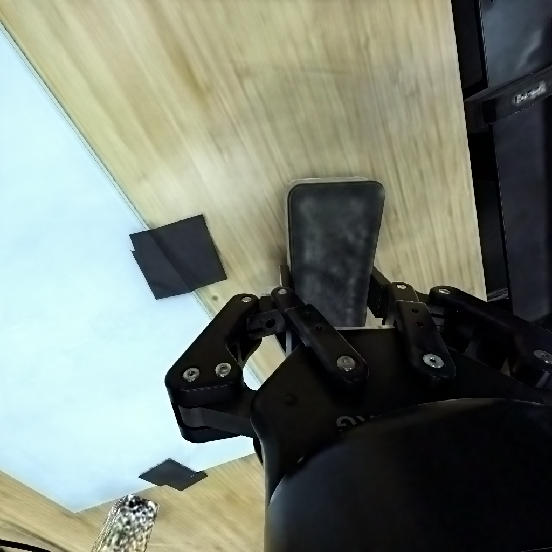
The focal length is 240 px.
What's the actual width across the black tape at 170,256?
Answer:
0.052 m
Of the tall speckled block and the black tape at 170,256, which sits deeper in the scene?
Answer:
the tall speckled block
